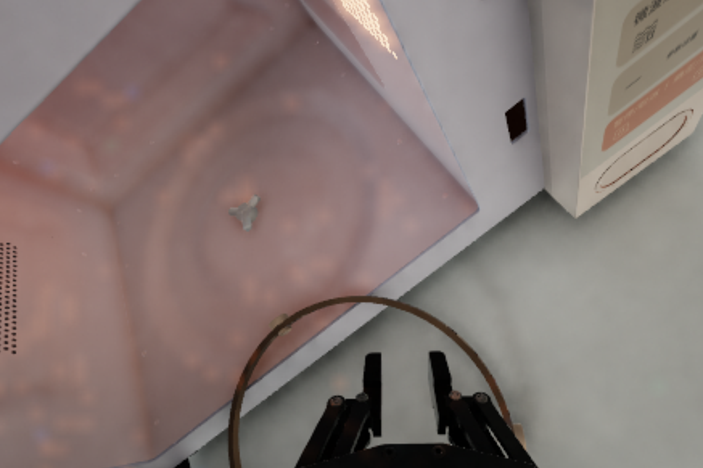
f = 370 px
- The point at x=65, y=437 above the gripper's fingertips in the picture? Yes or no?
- No.
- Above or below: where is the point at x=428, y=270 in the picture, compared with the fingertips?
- In the picture, the point at x=428, y=270 is above the fingertips.
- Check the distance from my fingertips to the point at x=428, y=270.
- 8.0 centimeters in a straight line.
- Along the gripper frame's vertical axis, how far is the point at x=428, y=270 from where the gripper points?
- It's 1.4 centimeters up in the gripper's frame.
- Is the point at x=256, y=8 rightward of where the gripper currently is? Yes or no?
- No.
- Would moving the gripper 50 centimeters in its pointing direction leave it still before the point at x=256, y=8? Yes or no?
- No.
